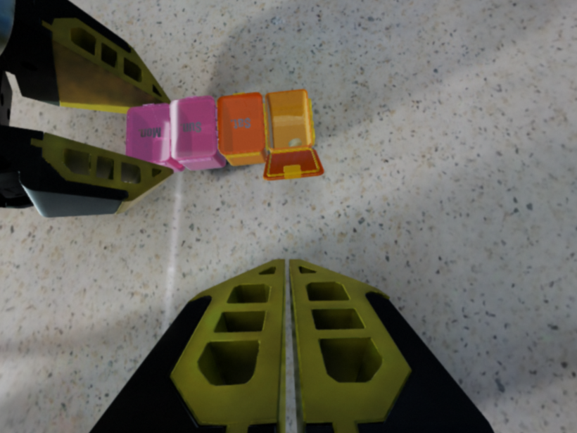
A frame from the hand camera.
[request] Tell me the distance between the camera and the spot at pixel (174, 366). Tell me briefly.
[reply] The depth is 44 millimetres.
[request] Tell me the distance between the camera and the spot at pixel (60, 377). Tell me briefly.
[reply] The depth is 150 millimetres.
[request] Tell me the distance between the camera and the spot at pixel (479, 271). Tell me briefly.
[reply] The depth is 147 millimetres.
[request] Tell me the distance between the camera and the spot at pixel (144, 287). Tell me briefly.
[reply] The depth is 156 millimetres.
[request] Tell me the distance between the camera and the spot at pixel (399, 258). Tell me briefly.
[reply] The depth is 151 millimetres.
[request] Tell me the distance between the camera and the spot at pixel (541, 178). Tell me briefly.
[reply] The depth is 154 millimetres.
